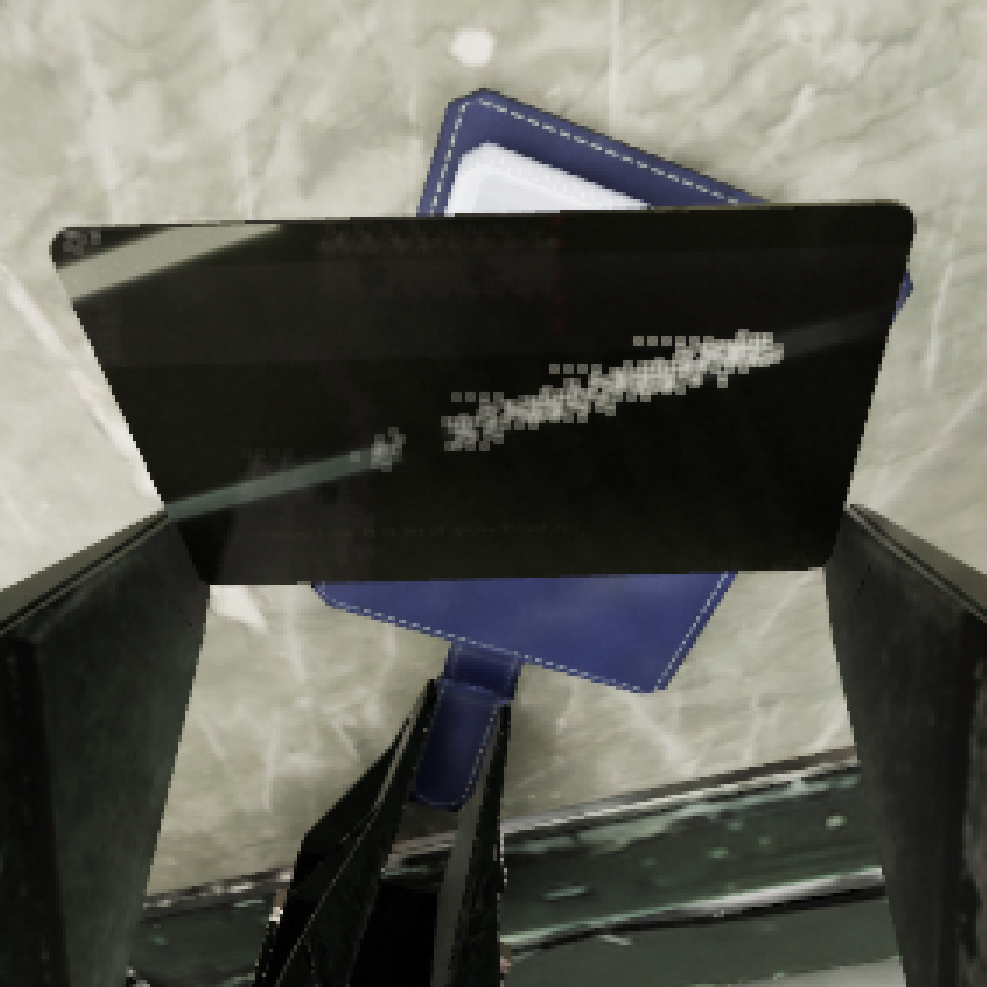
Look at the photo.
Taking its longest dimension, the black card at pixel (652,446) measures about 86 mm.
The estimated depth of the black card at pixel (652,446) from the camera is 128 mm.
